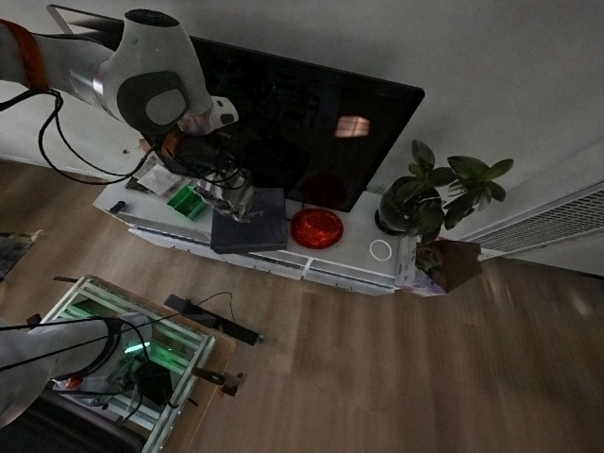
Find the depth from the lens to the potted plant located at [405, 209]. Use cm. Looks like 79.2 cm.
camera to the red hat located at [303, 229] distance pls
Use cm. Approximately 86.7 cm.
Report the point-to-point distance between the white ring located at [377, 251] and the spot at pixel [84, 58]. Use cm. Estimated: 102.0 cm.
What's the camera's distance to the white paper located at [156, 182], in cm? 93.7 cm or so.
